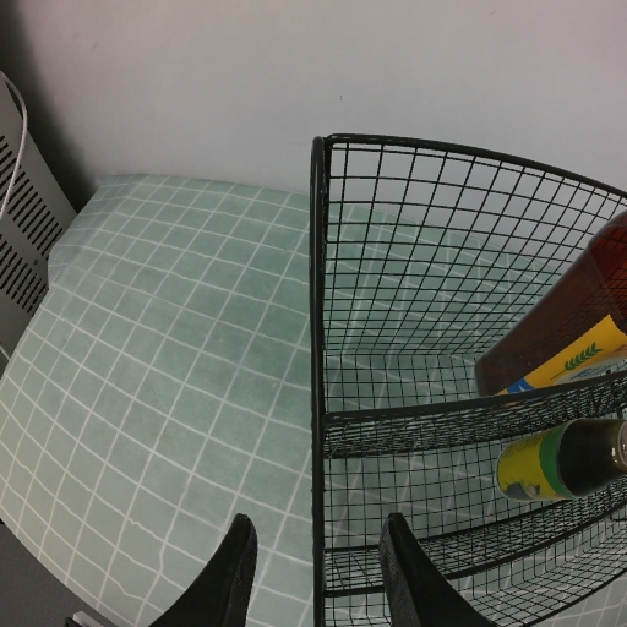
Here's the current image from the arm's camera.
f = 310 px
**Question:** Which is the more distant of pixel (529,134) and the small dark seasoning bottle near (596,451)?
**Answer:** pixel (529,134)

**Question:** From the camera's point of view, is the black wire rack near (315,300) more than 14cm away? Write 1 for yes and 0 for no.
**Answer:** 0

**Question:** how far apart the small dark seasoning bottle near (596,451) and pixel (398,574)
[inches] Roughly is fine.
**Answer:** 6in

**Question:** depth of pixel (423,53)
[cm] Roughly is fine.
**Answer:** 22cm

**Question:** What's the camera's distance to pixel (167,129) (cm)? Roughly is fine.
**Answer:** 40cm

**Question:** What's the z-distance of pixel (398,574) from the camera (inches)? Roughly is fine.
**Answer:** 3in

